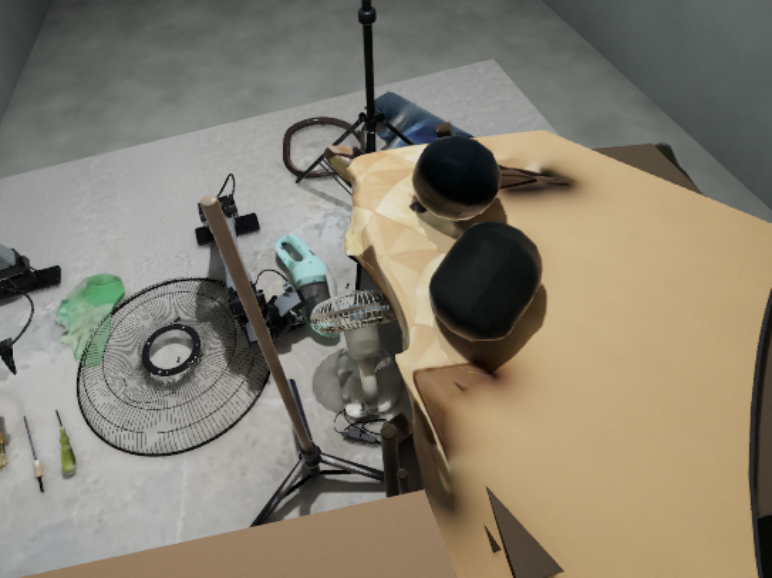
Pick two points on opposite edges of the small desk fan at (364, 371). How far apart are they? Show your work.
Physical size ≈ 30.3 cm
Opposite edges: (346, 294), (375, 414)
Size in pixels = sqrt((375 - 346)^2 + (414 - 294)^2) = 123 px
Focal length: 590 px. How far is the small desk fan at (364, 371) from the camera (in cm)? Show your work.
Depth = focal length * physical size / size in pixels = 590 * 30.3 / 123 = 145.3 cm
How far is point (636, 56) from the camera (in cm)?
215.5
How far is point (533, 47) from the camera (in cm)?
241.0
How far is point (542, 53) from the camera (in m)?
2.380
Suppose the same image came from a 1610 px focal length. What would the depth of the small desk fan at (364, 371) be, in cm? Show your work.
Depth = focal length * physical size / size in pixels = 1610 * 30.3 / 123 = 396.6 cm
